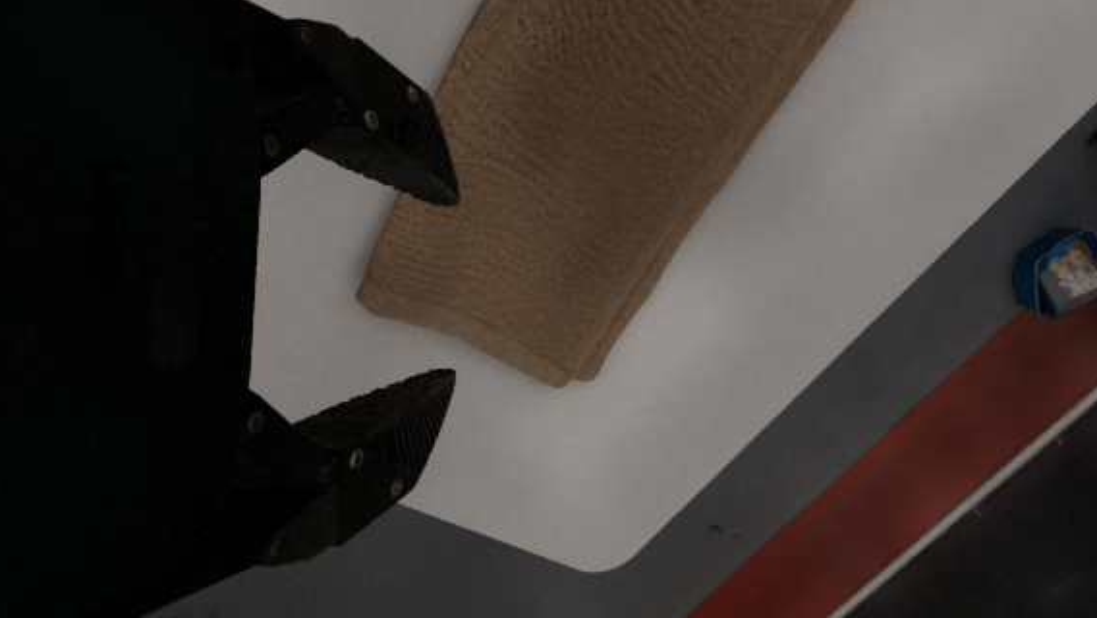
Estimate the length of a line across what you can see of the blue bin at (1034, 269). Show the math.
Real size ≈ 28.6 cm
Edges: (1043, 236), (1076, 310)
Size in the image = √((1076 − 1043)² + (310 − 236)²) = 81 px
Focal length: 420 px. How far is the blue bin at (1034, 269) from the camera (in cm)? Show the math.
Depth = focal length × real size ÷ size in the image = 420 × 28.6 ÷ 81 = 148.3 cm
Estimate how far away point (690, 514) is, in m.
1.62
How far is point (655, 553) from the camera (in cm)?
165.3
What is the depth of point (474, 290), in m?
0.26
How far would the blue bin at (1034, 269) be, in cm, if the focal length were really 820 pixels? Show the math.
Depth = focal length × real size ÷ size in the image = 820 × 28.6 ÷ 81 = 289.5 cm
